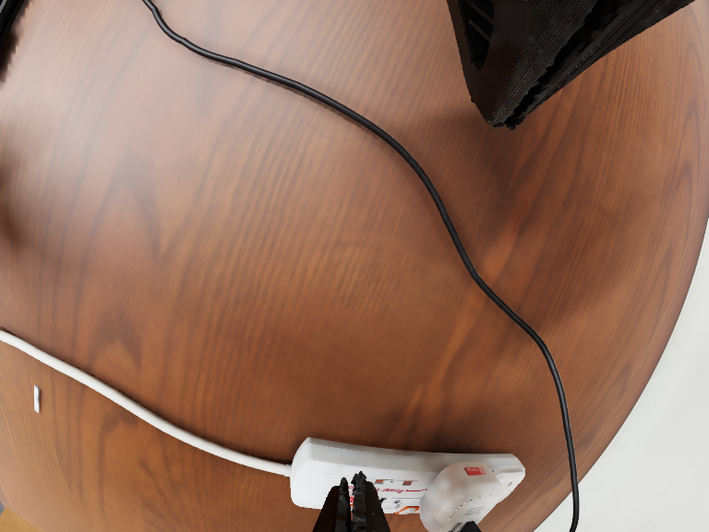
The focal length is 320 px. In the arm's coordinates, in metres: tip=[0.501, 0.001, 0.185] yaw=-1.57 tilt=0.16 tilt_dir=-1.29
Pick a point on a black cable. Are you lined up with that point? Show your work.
Black cable: at (569, 436)
Spot straight below the gripper: (327, 360)
Offset right in the image ≈ 0.125 m
Offset up in the image ≈ -0.024 m
Image right, in the arm's axes = (cos(yaw), sin(yaw)) = (cos(-1.57), sin(-1.57)) = (0.001, -1.000)
Image up, in the arm's axes = (-sin(yaw), cos(yaw)) = (1.000, 0.001)
Move = offset right × image right + offset up × image up = 0.125 × (0.001, -1.000) + (-0.024) × (1.000, 0.001) = (-0.024, -0.125) m
Target = tip + move = (0.501, 0.001) + (-0.024, -0.125) = (0.477, -0.124) m
Distance to move = √((-0.024)² + (-0.125)²) = 0.127 m
Lined up (within 0.02 m)? 0.127 ≥ 0.02, so no
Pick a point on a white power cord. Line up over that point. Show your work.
White power cord: at (226, 453)
Spot straight below the gripper: (327, 360)
Offset right in the image ≈ -0.076 m
Offset up in the image ≈ -0.073 m
Image right, in the arm's axes = (cos(yaw), sin(yaw)) = (cos(-1.57), sin(-1.57)) = (0.001, -1.000)
Image up, in the arm's axes = (-sin(yaw), cos(yaw)) = (1.000, 0.001)
Move = offset right × image right + offset up × image up = -0.076 × (0.001, -1.000) + (-0.073) × (1.000, 0.001) = (-0.073, 0.076) m
Target = tip + move = (0.501, 0.001) + (-0.073, 0.076) = (0.428, 0.077) m
Distance to move = √((-0.073)² + 0.076²) = 0.105 m
Lined up already (within 0.02 m)? 0.105 ≥ 0.02, so no
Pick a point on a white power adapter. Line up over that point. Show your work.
White power adapter: at (452, 492)
Spot straight below the gripper: (327, 360)
Offset right in the image ≈ 0.076 m
Offset up in the image ≈ -0.089 m
Image right, in the arm's axes = (cos(yaw), sin(yaw)) = (cos(-1.57), sin(-1.57)) = (0.001, -1.000)
Image up, in the arm's axes = (-sin(yaw), cos(yaw)) = (1.000, 0.001)
Move = offset right × image right + offset up × image up = 0.076 × (0.001, -1.000) + (-0.089) × (1.000, 0.001) = (-0.089, -0.076) m
Target = tip + move = (0.501, 0.001) + (-0.089, -0.076) = (0.412, -0.075) m
Distance to move = √((-0.089)² + (-0.076)²) = 0.117 m
Lined up already (within 0.02 m)? 0.117 ≥ 0.02, so no
